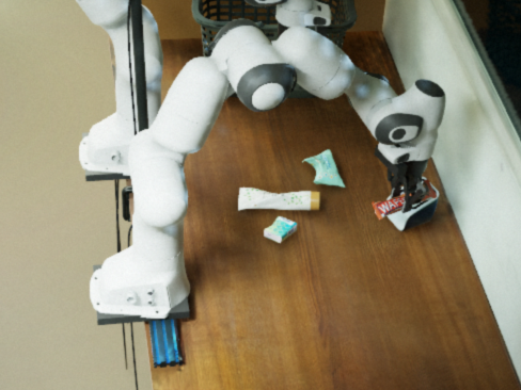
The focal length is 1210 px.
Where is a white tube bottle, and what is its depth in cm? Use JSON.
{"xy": [261, 199], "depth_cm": 302.3}
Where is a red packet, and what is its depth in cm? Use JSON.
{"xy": [391, 208], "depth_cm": 284.3}
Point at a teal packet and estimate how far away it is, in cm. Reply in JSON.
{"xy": [327, 163], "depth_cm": 313.6}
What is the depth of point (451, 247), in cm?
300.5
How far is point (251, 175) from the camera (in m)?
3.13
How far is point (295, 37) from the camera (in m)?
2.39
